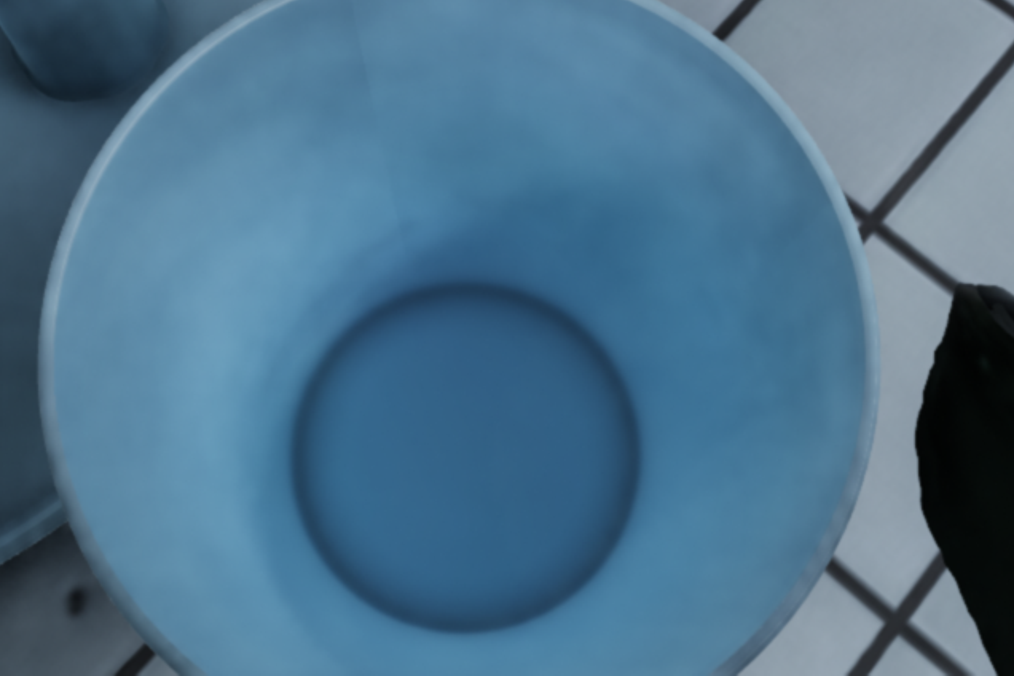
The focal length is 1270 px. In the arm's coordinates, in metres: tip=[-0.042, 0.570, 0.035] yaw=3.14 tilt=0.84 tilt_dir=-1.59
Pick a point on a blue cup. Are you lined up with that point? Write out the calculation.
Blue cup: pixel (547, 324)
Where the gripper would land, going straight down: (468, 444)
Offset right in the picture ≈ 0.013 m
Offset up in the picture ≈ 0.019 m
Picture right, in the arm's axes = (cos(yaw), sin(yaw)) = (cos(3.14), sin(3.14)) = (-1.000, 0.002)
Picture up, in the arm's axes = (-sin(yaw), cos(yaw)) = (-0.002, -1.000)
Move = offset right * picture right + offset up * picture up = 0.013 * (-1.000, 0.002) + 0.019 * (-0.002, -1.000) = (-0.013, -0.019) m
Target = tip + move = (-0.042, 0.570) + (-0.013, -0.019) = (-0.055, 0.551) m
Distance to move = sqrt((-0.013)^2 + (-0.019)^2) = 0.023 m
Lined up (within 0.02 m)? 0.023 >= 0.02, so no
